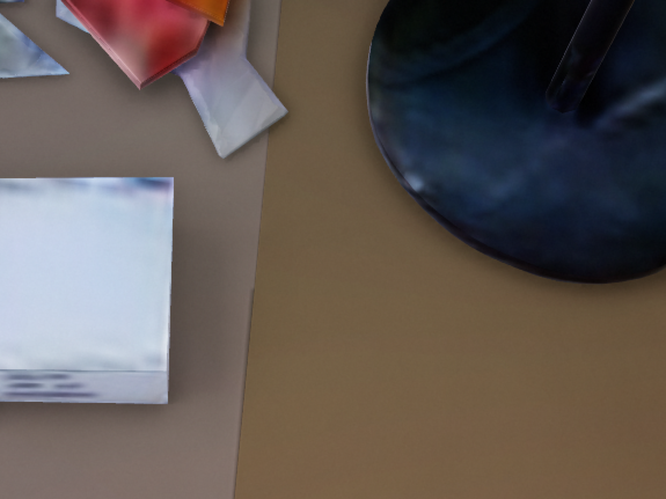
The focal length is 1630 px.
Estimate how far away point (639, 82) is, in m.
0.84
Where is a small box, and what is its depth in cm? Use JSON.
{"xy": [78, 320], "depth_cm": 72.8}
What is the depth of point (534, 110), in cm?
81.9
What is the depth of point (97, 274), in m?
0.74
